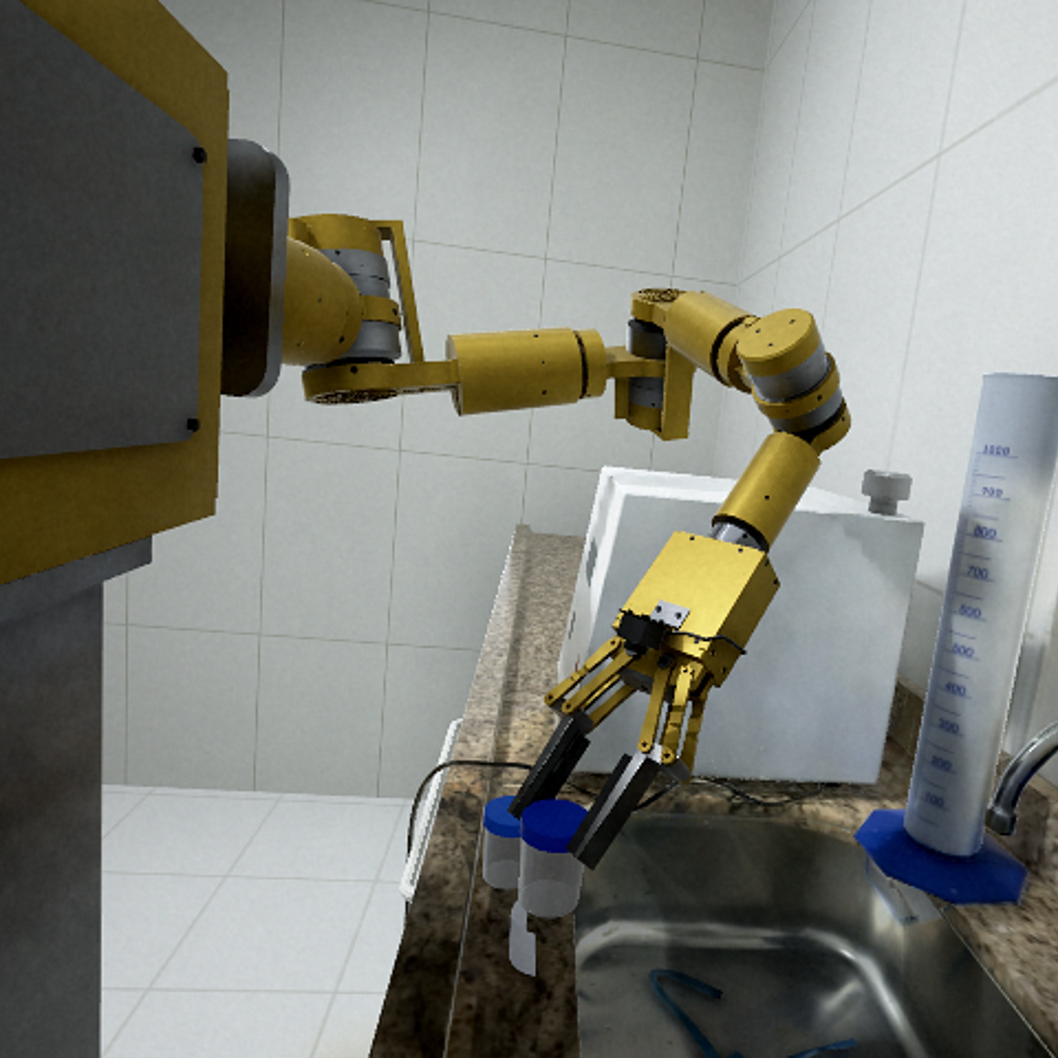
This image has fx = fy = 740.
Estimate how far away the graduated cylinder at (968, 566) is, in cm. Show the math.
Physical size ≈ 45.6 cm
Endpoints: (936, 896), (987, 372)
Size in the image = √((987 - 936)² + (896 - 372)²) = 526 px
Distance = focal length · physical size / size in the image = 740 · 45.6 / 526 = 64.2 cm
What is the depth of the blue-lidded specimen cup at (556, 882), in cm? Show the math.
Physical size ≈ 3.8 cm
Endpoints: (520, 876), (579, 886)
Size in the image = √((579 - 520)² + (886 - 876)²) = 60 px
Distance = focal length · physical size / size in the image = 740 · 3.8 / 60 = 46.9 cm
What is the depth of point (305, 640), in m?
2.200
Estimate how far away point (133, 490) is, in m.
0.356
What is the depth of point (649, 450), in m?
2.218
